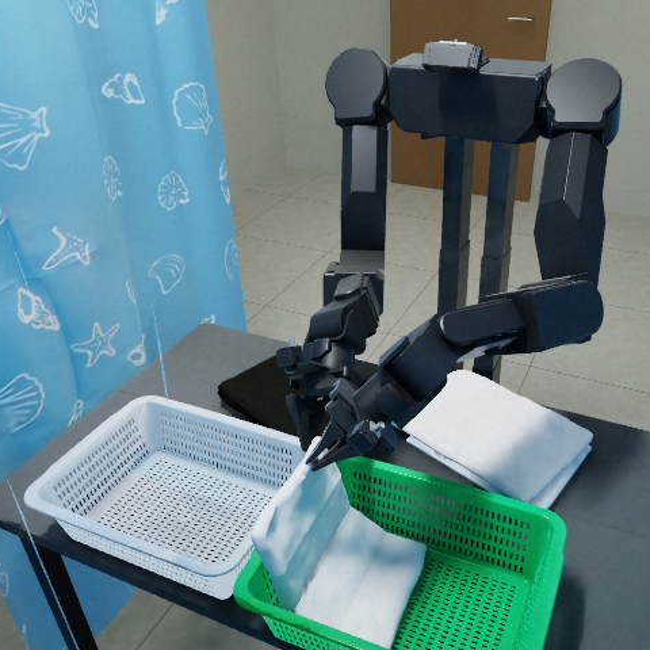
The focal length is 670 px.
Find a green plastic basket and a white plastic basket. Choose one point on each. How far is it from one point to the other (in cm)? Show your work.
Green plastic basket: at (517, 633), depth ≈ 84.4 cm
White plastic basket: at (217, 587), depth ≈ 86.1 cm
Gap in the image plane ≈ 38.5 cm
Depth gap = 86.1 - 84.4 = 1.7 cm
Total distance = √(gap in the image plane² + depth gap²) = √(38.5² + 1.7²) = 38.5 cm
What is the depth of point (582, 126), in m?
1.054
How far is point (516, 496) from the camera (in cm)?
101.5
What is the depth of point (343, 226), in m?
1.266
